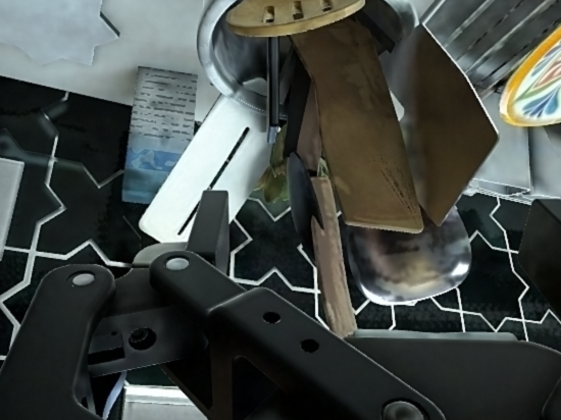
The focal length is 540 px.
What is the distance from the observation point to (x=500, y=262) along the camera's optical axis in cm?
80.2

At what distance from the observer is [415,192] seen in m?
0.311

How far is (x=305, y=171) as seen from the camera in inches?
15.11

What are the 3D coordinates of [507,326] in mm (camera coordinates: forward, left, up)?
(755, -311, -161)

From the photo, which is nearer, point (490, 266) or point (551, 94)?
point (551, 94)

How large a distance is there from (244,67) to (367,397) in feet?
1.158

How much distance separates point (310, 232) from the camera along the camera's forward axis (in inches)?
15.21

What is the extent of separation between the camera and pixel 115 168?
0.626 metres

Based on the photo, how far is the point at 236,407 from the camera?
9.9 centimetres

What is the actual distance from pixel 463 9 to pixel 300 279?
0.342m

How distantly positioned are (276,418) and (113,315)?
0.141ft

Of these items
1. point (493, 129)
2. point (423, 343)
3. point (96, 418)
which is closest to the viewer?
point (96, 418)

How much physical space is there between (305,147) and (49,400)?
33.4 centimetres

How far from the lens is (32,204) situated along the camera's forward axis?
0.570 meters

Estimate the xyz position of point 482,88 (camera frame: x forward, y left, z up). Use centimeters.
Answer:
(60.0, -22.0, 13.3)

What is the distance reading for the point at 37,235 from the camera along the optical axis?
1.832 ft

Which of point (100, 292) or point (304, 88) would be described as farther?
point (304, 88)
